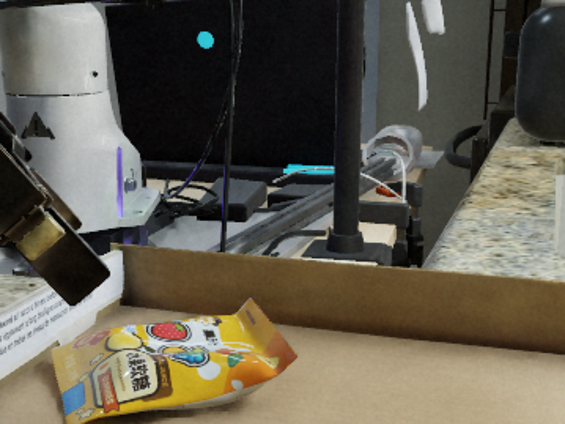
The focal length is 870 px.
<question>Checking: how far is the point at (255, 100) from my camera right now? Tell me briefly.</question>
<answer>1.396 m, roughly.</answer>
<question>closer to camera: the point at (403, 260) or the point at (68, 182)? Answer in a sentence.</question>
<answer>Pretty sure it's the point at (68, 182).</answer>
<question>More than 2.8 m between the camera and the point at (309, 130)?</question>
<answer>No</answer>
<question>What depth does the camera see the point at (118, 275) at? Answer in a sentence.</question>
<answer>It's roughly 0.529 m from the lens.</answer>
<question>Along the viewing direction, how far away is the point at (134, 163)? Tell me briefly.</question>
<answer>Approximately 1.001 m.</answer>
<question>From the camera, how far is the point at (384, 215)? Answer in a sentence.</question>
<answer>The depth is 1.146 m.</answer>
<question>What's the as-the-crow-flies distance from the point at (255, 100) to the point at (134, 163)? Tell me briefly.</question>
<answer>Looks like 0.433 m.</answer>
